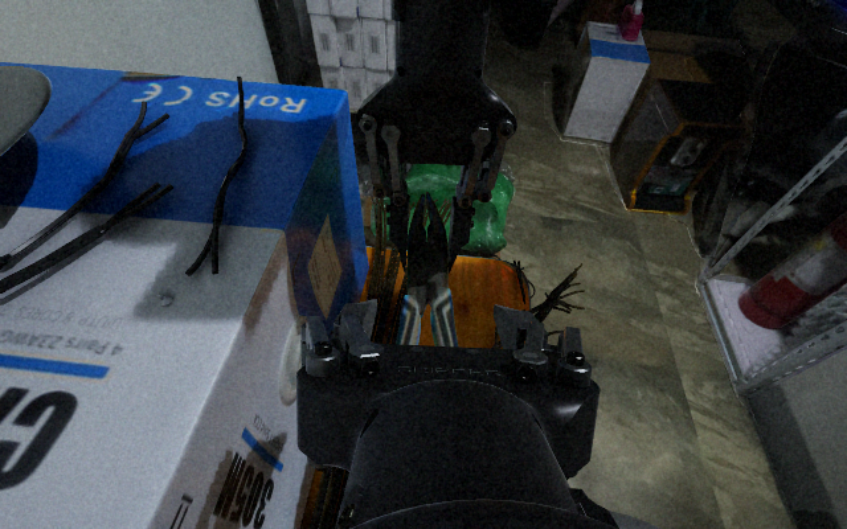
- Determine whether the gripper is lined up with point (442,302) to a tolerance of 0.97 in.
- yes
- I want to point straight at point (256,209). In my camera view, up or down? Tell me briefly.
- Move the hand up.
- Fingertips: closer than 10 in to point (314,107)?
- yes
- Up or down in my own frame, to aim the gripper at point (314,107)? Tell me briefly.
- You'd move up.
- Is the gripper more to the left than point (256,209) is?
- no
